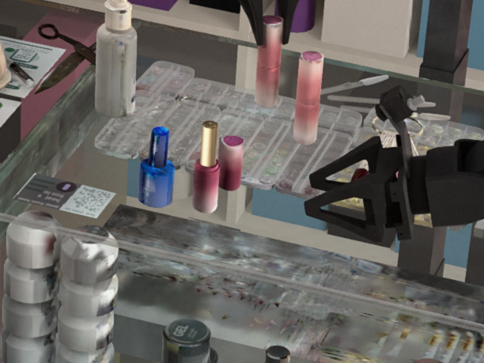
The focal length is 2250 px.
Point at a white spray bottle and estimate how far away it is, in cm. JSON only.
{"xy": [118, 71], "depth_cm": 233.6}
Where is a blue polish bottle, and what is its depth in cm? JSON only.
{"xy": [156, 193], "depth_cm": 220.7}
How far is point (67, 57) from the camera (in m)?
2.479
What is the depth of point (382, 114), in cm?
213.0
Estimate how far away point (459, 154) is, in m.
2.166
